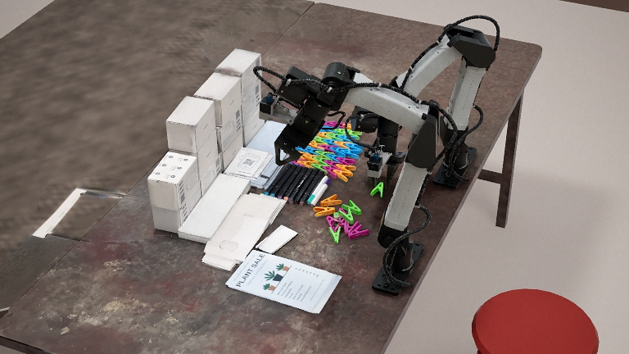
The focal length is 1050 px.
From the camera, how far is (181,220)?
8.773 feet

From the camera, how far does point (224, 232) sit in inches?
105.69

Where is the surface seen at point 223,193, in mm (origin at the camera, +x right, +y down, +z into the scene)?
(-242, 45, 2801)

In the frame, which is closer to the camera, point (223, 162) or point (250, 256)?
point (250, 256)

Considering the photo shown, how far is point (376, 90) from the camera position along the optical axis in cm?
228.2

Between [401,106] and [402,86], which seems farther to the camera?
[402,86]

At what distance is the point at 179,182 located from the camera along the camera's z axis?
8.544ft

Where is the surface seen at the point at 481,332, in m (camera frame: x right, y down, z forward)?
(0.449, 0.416, 2.808)

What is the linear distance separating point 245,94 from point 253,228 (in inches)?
16.39

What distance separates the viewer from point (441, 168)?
9.507 feet

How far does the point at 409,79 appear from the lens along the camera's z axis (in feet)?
8.863

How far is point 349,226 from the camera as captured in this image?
2.698m

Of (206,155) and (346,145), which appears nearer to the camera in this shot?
(206,155)

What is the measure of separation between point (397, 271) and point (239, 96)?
68.0 centimetres

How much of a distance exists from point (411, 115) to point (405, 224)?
300 mm

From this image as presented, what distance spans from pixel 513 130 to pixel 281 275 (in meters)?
1.378

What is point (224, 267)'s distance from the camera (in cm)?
258.4
